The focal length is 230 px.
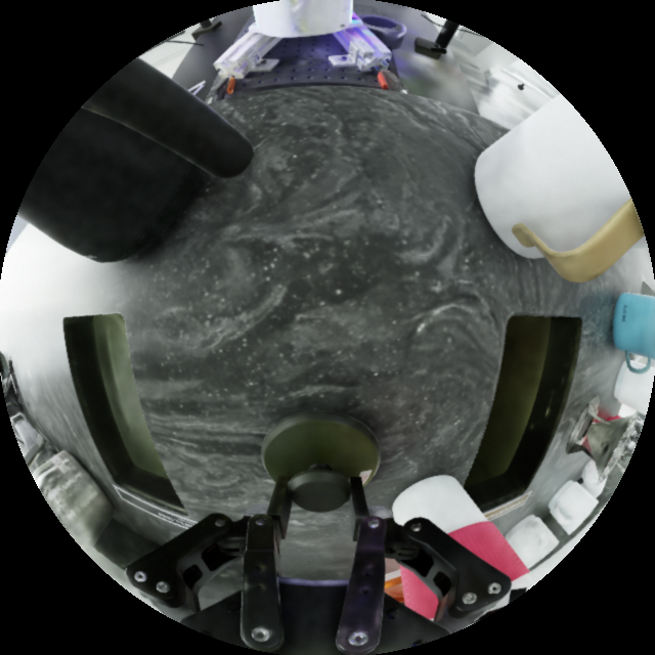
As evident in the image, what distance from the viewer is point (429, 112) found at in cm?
10.8

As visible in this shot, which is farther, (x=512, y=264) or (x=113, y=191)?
(x=512, y=264)

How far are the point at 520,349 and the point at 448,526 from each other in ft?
1.17

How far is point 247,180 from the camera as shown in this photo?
120mm

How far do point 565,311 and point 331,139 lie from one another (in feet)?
0.82

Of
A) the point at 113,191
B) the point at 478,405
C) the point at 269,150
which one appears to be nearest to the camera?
the point at 113,191

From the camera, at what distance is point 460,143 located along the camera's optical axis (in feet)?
0.37

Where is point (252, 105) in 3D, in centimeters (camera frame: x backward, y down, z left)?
(-10.8, -17.0, 5.8)

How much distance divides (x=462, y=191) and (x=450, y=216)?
0.03m

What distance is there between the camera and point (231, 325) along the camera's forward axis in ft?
0.44

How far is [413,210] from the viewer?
0.404ft

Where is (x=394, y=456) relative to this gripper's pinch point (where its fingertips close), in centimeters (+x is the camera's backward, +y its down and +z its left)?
(-3.1, -0.1, -5.6)

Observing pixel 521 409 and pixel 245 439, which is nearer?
pixel 245 439

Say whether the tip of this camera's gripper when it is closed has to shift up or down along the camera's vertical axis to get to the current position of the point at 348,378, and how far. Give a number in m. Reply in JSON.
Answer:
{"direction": "up", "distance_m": 0.068}

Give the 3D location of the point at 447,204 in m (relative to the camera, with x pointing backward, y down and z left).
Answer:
(-0.122, -0.082, -0.080)

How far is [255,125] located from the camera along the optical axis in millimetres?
112

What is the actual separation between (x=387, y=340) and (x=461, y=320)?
54 mm

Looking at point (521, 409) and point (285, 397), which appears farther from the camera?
point (521, 409)

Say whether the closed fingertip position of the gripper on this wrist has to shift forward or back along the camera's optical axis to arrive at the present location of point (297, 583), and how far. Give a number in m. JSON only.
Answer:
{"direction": "back", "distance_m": 0.076}

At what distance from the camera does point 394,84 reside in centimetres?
17.0

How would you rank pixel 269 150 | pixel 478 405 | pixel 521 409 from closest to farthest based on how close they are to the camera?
pixel 269 150 < pixel 478 405 < pixel 521 409

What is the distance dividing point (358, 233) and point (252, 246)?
6.4cm

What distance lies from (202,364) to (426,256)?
0.16 meters

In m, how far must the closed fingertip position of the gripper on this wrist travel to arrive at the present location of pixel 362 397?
0.07

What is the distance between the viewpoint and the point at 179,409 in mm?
144

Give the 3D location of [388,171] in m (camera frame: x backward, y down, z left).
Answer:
(-0.119, -0.100, -0.039)

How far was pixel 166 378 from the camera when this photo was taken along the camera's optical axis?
0.461 feet
